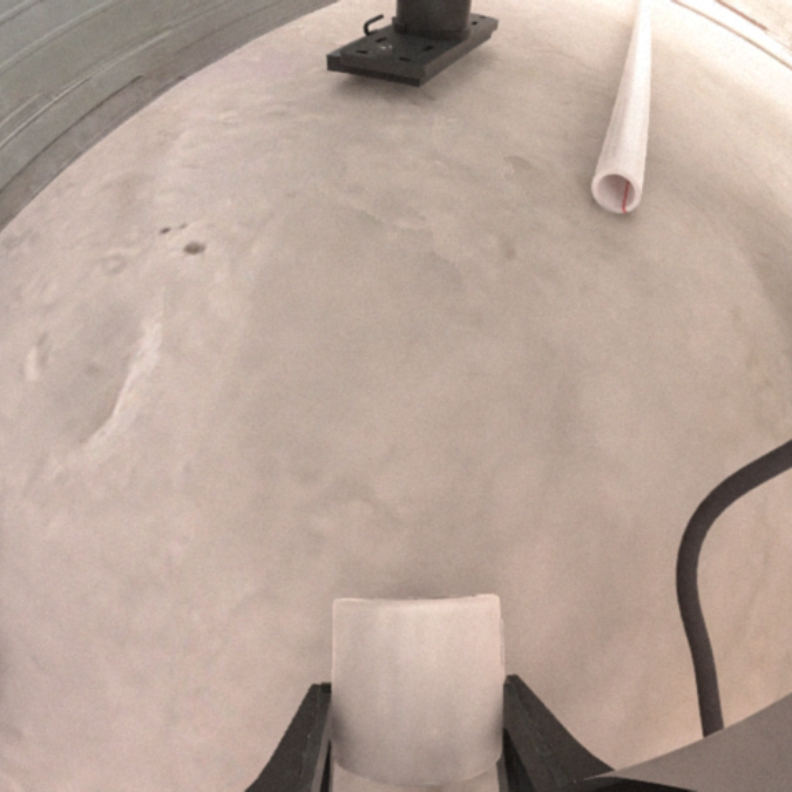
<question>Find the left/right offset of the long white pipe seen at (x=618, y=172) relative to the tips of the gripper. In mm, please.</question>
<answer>127 millimetres right</answer>
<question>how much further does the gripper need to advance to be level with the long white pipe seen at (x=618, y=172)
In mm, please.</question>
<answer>168 millimetres</answer>
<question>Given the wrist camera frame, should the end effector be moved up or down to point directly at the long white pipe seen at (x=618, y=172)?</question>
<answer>up</answer>
